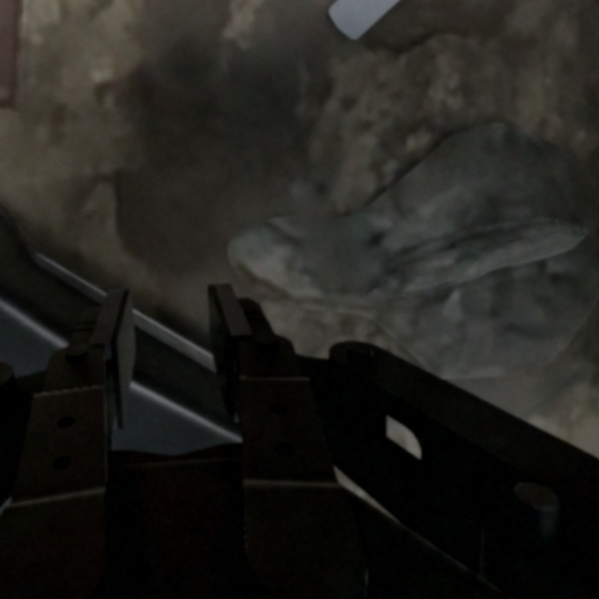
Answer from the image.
Prompt: ok so the spot at pixel (456,464) and the grey rag seen at (525,247), which one is further away from the camera in this shot
Response: My answer is the grey rag seen at (525,247).

Prompt: the spot at pixel (302,299) further than 400 mm from cam
Response: No.

Prompt: What's the camera-distance offset of the spot at pixel (398,185) beyond the spot at pixel (308,413)? In millimetres, please.
Response: The spot at pixel (398,185) is farther by 190 mm.

Prompt: Which is nearer in depth, the spot at pixel (18,6) or the spot at pixel (119,326)?
Response: The nearer one is the spot at pixel (119,326).

Prompt: What is the depth value of the spot at pixel (409,485)? In millimetres, please.
Response: The spot at pixel (409,485) sits about 112 mm away.

